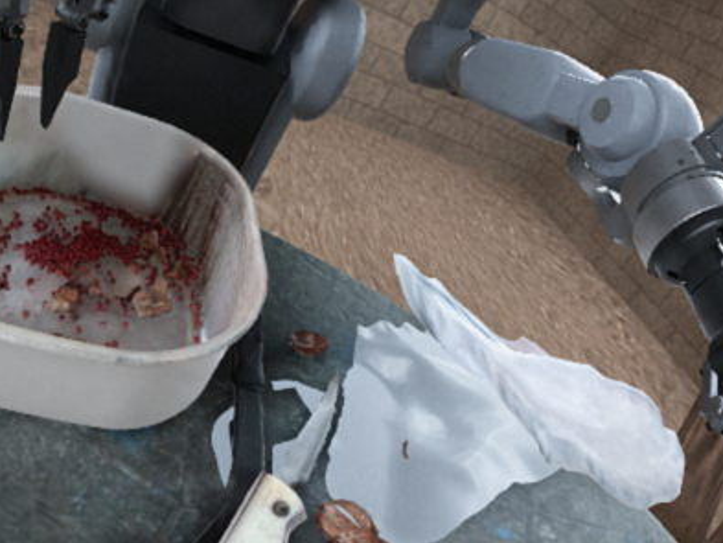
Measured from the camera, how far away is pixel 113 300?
29.0cm

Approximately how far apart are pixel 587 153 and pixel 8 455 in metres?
0.405

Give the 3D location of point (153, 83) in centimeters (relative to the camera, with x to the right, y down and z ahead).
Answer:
(-19.5, -16.1, 40.8)

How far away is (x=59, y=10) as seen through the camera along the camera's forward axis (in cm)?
20.5

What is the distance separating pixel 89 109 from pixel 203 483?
0.250 metres

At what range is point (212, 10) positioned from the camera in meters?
0.372

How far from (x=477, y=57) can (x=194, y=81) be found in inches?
10.88

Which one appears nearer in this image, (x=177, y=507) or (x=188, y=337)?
(x=177, y=507)

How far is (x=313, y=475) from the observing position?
270mm

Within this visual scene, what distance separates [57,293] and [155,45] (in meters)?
0.237

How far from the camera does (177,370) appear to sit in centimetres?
21.1

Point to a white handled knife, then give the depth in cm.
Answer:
[267, 507], 22.5 cm

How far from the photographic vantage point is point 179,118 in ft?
1.452

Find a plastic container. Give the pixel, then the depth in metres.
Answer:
(172, 177), 0.349 metres

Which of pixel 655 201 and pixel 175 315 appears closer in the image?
pixel 655 201

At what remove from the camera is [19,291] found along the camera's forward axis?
25.4 cm

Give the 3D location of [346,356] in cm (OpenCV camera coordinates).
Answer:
(-1.1, 6.2, 36.3)

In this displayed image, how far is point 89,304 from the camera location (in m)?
0.278

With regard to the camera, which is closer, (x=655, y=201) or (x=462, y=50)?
(x=655, y=201)

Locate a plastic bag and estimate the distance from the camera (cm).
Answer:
(541,405), 30.5 cm
